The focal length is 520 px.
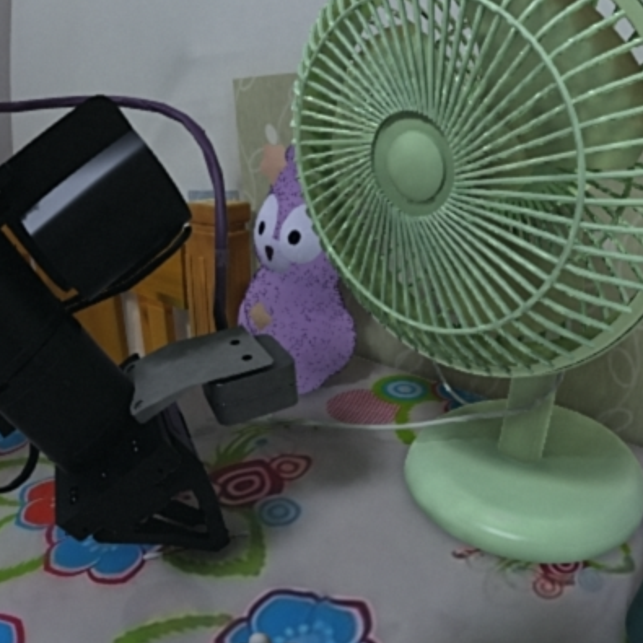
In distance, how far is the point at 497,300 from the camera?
20.1 centimetres

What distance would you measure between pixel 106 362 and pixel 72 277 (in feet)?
0.16

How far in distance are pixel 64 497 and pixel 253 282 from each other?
0.33 meters

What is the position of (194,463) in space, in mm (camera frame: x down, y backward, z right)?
(65, -228, -58)

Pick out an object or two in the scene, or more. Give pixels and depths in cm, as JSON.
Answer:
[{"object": "green desk fan", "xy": [370, 135], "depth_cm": 22.0}]

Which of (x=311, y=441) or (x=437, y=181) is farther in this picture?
(x=311, y=441)

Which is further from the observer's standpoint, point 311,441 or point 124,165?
point 311,441

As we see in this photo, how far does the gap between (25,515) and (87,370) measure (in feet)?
0.56

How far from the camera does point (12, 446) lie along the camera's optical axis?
0.37 m

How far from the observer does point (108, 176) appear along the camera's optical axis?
0.19 m

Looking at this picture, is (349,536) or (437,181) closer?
(437,181)

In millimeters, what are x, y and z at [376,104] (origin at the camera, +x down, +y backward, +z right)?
(-93, -211, 24)

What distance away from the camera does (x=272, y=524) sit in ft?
1.01

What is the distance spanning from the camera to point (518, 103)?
0.662ft

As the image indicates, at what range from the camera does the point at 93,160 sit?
186 millimetres

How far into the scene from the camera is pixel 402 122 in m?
0.21

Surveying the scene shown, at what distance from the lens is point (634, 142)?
14.3 centimetres

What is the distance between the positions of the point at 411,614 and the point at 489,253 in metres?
0.18
